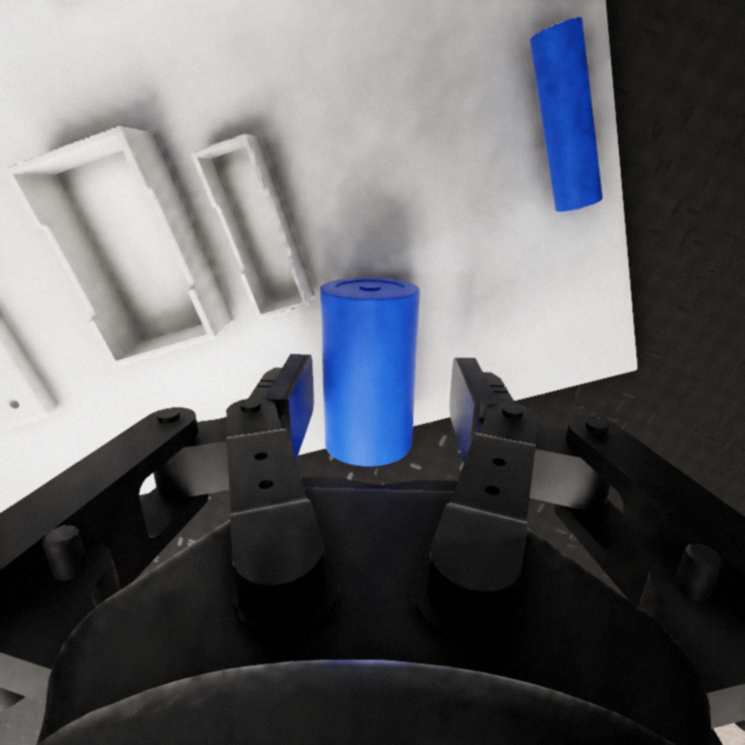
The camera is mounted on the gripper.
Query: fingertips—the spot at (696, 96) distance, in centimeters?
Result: 13.7 centimeters
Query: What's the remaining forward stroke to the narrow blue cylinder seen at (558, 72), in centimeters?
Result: 1.2 centimeters
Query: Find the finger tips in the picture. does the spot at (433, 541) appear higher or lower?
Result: lower
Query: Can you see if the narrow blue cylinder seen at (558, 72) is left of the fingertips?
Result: no
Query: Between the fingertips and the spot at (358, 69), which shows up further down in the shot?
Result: the fingertips
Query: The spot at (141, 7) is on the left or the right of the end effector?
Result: left
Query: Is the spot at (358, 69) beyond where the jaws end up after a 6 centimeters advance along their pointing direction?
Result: no
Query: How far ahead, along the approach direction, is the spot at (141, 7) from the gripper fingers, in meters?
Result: 0.024 meters
